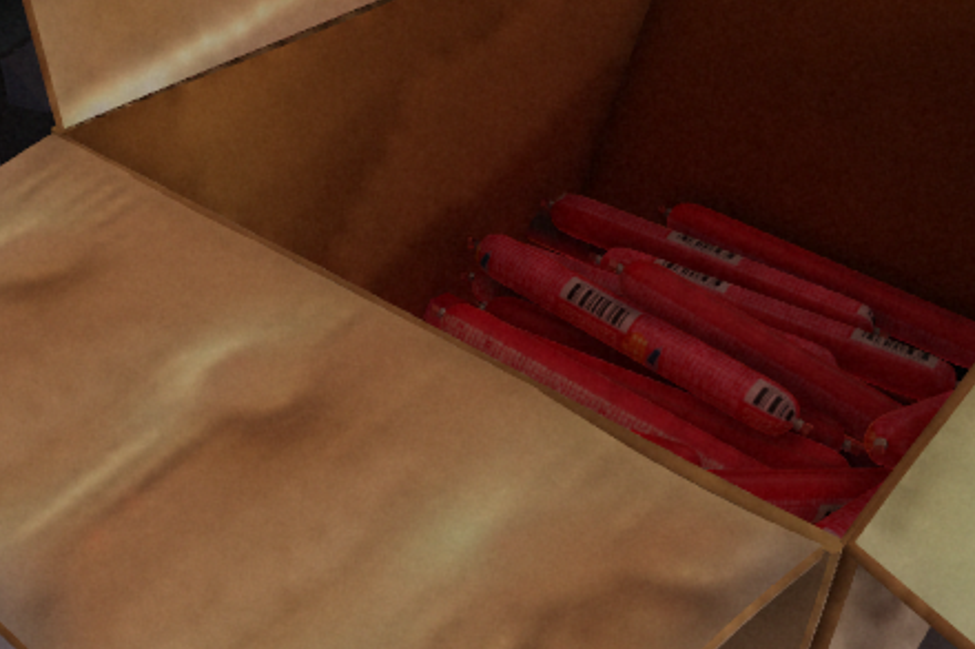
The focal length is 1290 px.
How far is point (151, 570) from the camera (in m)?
0.226
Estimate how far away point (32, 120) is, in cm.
75.2
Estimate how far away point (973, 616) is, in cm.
21.8
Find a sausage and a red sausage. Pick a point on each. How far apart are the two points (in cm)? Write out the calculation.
Sausage: pixel (559, 284), depth: about 48.4 cm
Red sausage: pixel (736, 333), depth: about 45.6 cm
Difference in the image plane: about 6.1 cm
Depth difference = 48.4 - 45.6 = 2.8 cm
Total distance = sqrt(difference in the image plane^2 + depth difference^2) = sqrt(6.1^2 + 2.8^2) = 6.7 cm
